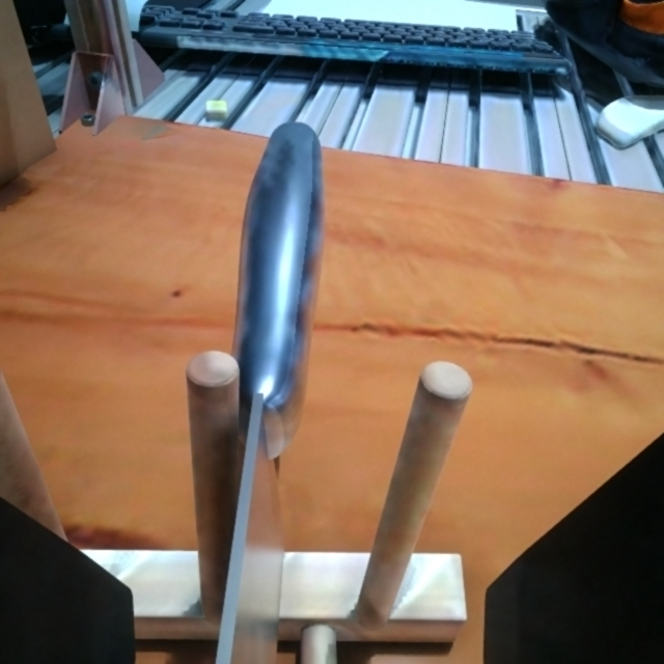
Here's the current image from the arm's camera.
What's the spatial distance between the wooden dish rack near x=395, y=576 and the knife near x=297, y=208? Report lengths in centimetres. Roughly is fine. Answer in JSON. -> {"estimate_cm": 10}
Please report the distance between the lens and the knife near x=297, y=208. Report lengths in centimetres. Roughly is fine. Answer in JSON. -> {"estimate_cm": 15}
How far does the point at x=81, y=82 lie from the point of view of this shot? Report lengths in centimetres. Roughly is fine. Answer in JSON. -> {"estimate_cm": 41}
